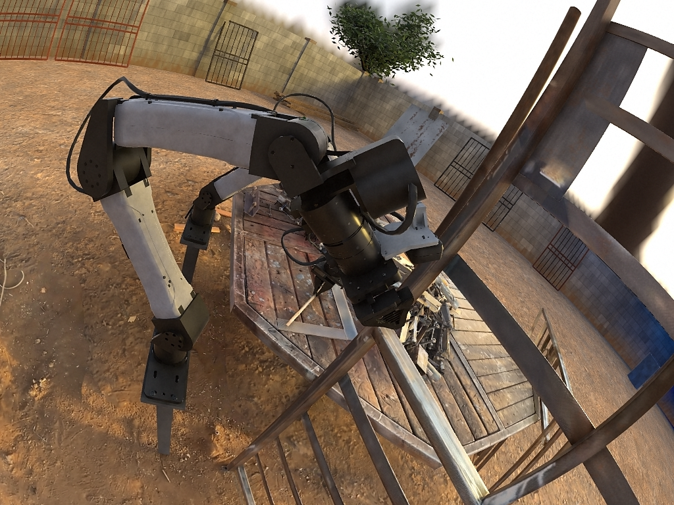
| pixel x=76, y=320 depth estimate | 96.8 cm |
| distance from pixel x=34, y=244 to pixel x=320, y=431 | 178.8 cm |
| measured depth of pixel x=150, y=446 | 79.2 cm |
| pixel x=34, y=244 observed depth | 103.9 cm |
